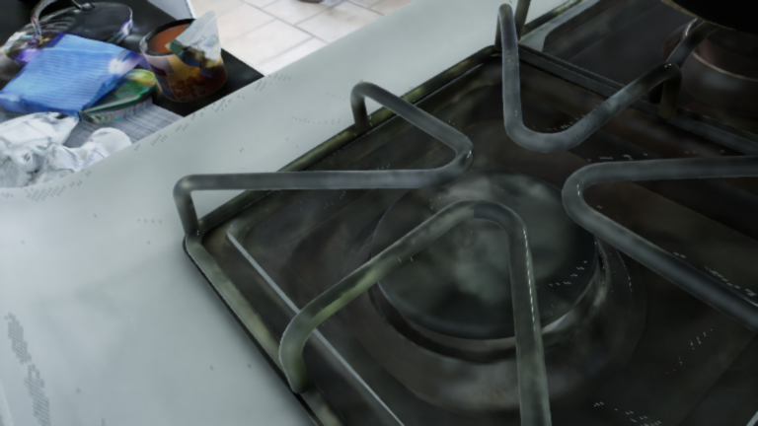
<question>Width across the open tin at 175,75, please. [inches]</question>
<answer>About 3.3 inches, judging by the image.</answer>
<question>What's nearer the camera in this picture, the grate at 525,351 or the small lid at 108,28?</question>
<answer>The grate is the nearer one.</answer>
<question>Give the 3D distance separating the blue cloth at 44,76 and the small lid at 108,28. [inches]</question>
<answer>5.3 inches</answer>
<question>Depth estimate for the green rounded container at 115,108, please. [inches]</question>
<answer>Close to 25.6 inches.</answer>
